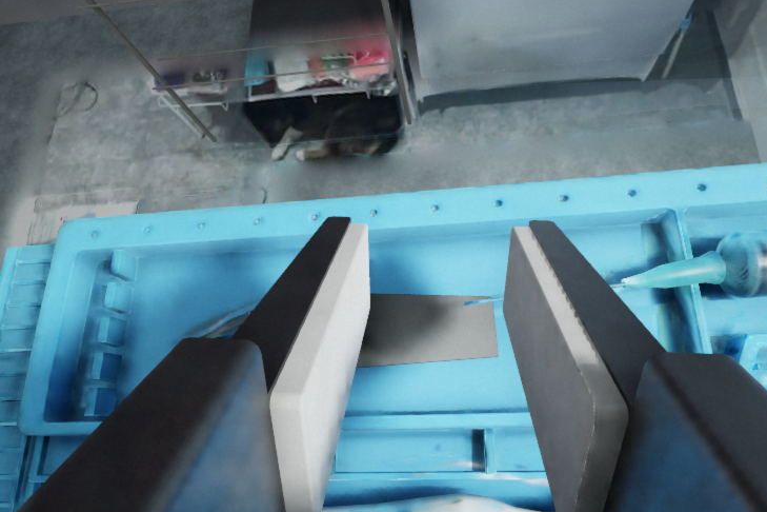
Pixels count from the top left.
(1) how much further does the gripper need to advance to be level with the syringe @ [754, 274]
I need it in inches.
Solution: about 0.4 in
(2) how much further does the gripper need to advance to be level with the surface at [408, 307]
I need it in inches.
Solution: about 0.8 in
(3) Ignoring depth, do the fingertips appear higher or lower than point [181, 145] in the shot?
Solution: lower
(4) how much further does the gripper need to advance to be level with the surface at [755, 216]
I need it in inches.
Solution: about 1.2 in
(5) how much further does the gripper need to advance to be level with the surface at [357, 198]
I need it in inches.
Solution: about 1.4 in
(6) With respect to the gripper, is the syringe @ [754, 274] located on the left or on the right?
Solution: right
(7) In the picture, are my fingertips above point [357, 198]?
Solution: no
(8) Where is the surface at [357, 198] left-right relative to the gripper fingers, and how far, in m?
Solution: left 0.020 m
